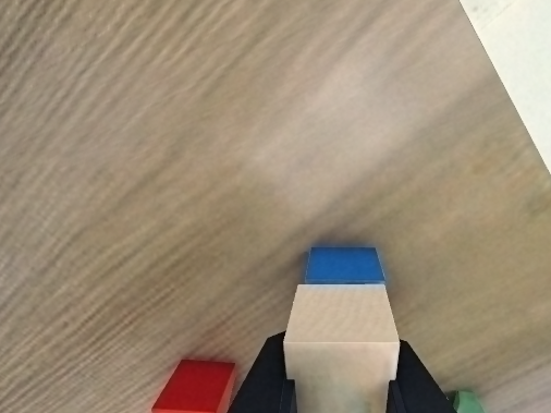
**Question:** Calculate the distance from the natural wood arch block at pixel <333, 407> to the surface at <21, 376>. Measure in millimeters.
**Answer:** 199

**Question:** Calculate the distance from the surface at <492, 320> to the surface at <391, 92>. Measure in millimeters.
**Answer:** 119

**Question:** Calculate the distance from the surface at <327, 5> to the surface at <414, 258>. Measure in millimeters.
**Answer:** 101

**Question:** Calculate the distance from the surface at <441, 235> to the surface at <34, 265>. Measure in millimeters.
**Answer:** 190

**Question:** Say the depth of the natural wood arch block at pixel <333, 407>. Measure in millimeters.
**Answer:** 74

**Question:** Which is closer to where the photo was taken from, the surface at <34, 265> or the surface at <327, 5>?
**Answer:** surface at <327, 5>

